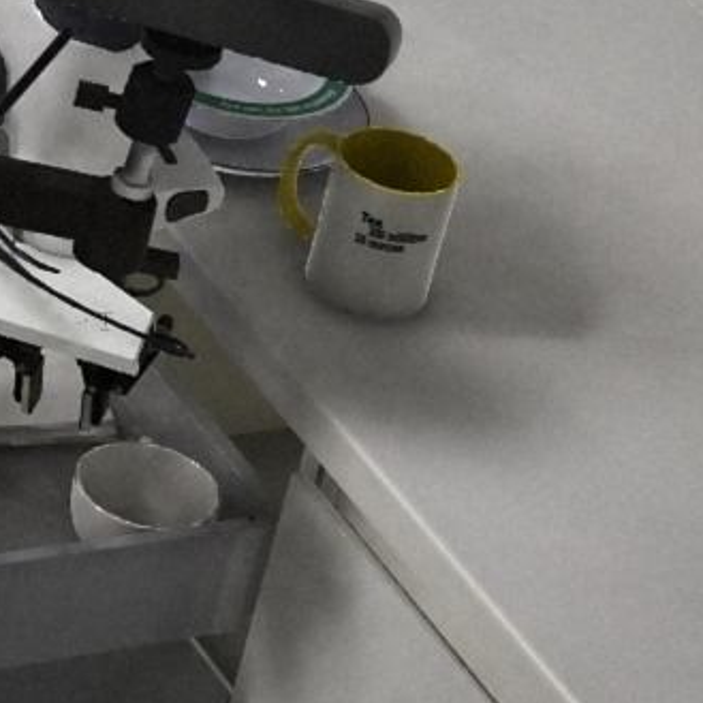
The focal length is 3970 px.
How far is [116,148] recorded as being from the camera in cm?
235.3

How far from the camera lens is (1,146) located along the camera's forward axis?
3021mm

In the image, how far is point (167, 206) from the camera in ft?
7.96

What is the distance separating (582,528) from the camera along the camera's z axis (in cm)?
241.5

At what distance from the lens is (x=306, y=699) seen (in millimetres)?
2522

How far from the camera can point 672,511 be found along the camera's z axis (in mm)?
2454

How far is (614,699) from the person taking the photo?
227.6 centimetres

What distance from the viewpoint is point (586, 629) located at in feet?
7.64
